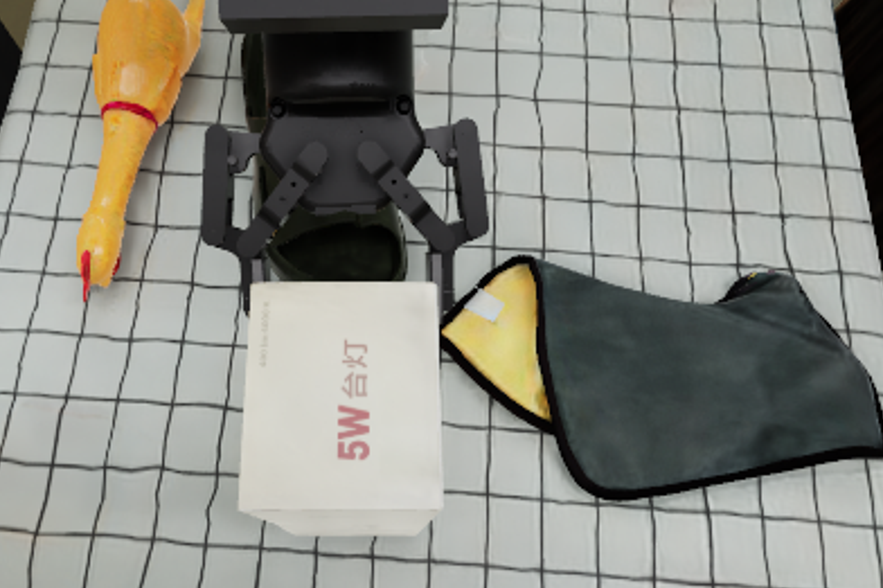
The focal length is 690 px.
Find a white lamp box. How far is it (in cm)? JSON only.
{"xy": [354, 345], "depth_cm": 29.4}
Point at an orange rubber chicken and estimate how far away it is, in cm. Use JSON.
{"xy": [140, 55], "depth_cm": 51.0}
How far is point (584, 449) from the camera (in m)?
0.470
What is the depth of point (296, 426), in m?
0.284
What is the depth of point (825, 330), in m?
0.471
